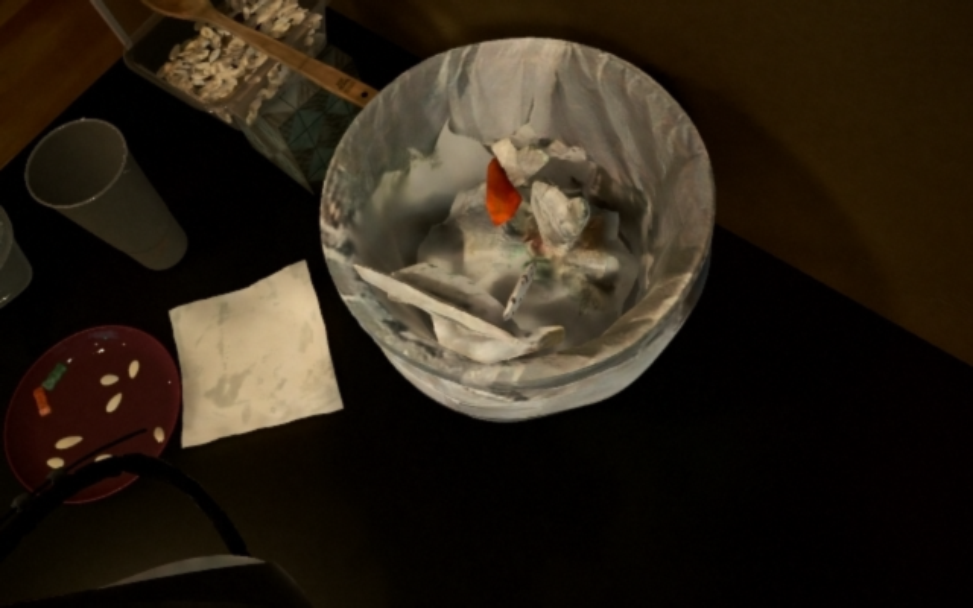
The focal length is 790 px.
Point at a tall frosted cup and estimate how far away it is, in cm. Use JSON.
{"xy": [123, 212], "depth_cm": 76.4}
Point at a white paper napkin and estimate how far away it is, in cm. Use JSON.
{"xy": [239, 342], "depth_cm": 84.1}
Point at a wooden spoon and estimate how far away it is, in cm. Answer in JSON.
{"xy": [351, 90], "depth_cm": 70.2}
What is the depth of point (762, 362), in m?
0.77
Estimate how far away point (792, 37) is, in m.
0.57
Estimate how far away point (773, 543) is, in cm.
70.8
